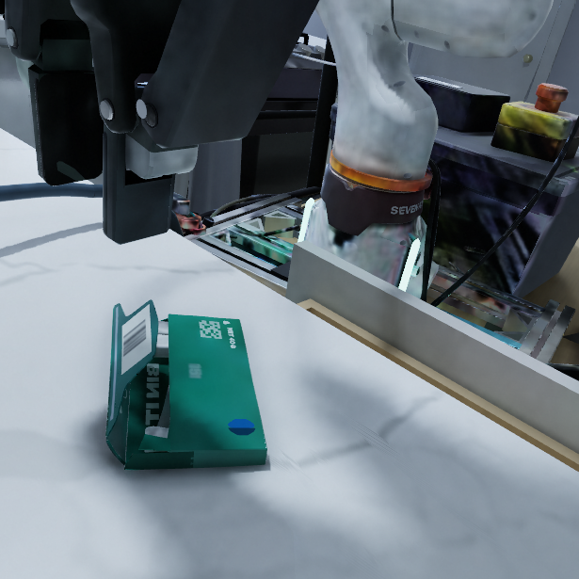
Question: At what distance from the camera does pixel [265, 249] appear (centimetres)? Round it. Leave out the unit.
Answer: 78

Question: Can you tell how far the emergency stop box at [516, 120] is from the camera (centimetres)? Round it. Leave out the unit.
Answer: 75

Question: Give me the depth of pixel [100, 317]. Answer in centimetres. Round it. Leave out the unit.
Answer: 28

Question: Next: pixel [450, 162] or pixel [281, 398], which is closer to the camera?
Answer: pixel [281, 398]

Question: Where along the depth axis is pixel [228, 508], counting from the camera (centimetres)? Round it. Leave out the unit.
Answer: 19

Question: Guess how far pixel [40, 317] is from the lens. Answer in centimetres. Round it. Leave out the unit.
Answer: 27

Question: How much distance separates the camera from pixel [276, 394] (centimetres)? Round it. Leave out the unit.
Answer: 25

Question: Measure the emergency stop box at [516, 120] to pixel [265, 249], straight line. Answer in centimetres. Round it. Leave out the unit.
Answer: 38

